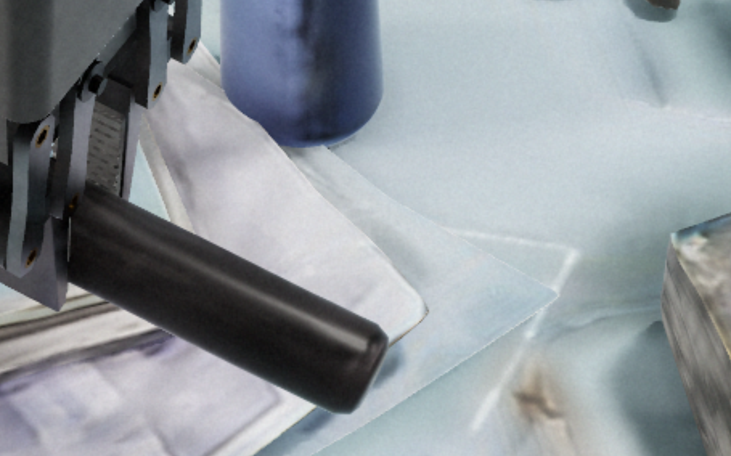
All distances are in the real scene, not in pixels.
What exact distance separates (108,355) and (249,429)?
0.061 meters

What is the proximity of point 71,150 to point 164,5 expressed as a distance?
46 millimetres

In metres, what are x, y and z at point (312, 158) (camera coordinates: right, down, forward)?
(-0.020, -0.027, 0.513)

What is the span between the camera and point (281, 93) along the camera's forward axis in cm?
49.4

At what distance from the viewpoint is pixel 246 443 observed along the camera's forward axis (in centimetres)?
42.8

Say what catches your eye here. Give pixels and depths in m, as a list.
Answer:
- hand roller [339,363]: 0.376 m

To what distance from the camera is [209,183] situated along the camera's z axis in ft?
1.632

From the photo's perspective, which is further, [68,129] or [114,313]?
[114,313]

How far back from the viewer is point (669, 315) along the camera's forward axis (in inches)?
17.72

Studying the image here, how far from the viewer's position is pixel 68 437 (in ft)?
1.430

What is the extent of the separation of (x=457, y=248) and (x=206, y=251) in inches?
5.00

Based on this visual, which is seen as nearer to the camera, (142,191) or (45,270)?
(45,270)

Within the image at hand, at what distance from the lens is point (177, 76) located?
53.1 cm

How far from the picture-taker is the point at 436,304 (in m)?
0.473

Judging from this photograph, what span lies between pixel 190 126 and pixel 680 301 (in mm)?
197

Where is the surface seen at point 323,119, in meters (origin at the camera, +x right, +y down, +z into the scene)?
(-0.016, -0.041, 0.505)

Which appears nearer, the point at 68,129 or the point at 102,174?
the point at 68,129

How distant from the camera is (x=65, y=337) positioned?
0.453 meters
